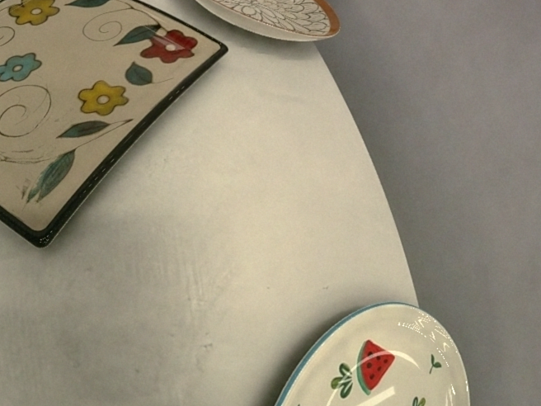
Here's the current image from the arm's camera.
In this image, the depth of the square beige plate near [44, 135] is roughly 15.1 cm.
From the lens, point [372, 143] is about 38.6 cm away.
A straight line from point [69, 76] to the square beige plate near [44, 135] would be 5.6 cm long.
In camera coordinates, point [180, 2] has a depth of 28.8 cm.
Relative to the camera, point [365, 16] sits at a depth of 37.1 cm.
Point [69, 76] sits 17.6 cm from the camera.
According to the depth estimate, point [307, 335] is 18.2 cm from the camera.
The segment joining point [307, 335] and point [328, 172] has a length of 13.1 cm.
